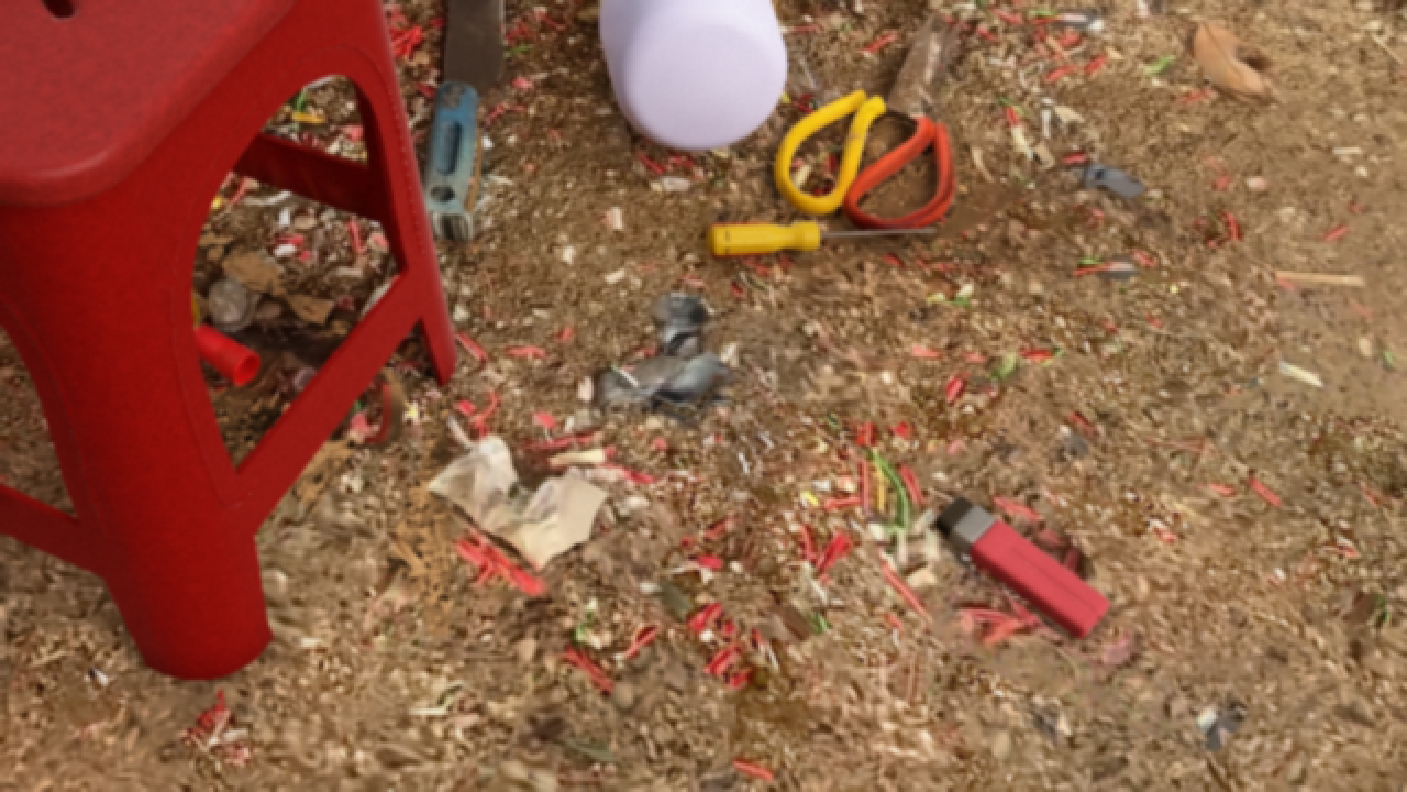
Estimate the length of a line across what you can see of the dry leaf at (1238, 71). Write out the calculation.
Real size ≈ 5.9 cm
Edge pixels: (1198, 30), (1263, 96)
Apparent size = sqrt((1263 - 1198)^2 + (96 - 30)^2) = 93 px
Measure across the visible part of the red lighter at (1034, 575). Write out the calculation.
Real size ≈ 8.4 cm
Edge pixels: (945, 509), (1097, 622)
Apparent size = sqrt((1097 - 945)^2 + (622 - 509)^2) = 189 px
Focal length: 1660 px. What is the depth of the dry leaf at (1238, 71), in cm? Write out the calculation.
Distance = focal length * real size / apparent size = 1660 * 5.9 / 93 = 105.3 cm
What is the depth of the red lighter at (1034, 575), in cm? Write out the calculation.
Distance = focal length * real size / apparent size = 1660 * 8.4 / 189 = 73.8 cm
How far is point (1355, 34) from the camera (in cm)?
106.8
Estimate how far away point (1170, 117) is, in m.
0.98
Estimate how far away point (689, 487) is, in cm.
76.8
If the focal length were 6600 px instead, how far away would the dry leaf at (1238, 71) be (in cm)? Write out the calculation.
Distance = focal length * real size / apparent size = 6600 * 5.9 / 93 = 418.7 cm
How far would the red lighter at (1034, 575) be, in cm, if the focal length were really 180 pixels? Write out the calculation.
Distance = focal length * real size / apparent size = 180 * 8.4 / 189 = 8.0 cm
